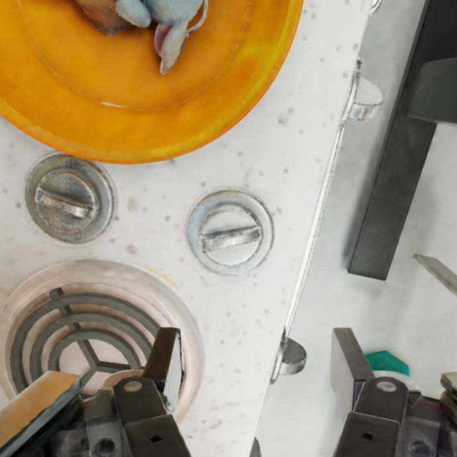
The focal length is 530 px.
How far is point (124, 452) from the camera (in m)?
0.14
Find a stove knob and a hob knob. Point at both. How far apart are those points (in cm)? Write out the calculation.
Stove knob: at (224, 238), depth ~ 29.6 cm
Hob knob: at (57, 197), depth ~ 29.0 cm
Gap in the image plane ~ 9.4 cm
Depth gap = 29.6 - 29.0 = 0.6 cm
Total distance = sqrt(gap in the image plane**2 + depth gap**2) = sqrt(9.4**2 + 0.6**2) = 9.4 cm
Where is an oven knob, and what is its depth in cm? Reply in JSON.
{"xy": [292, 360], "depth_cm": 38.5}
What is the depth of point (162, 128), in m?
0.26
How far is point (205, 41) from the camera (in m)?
0.26
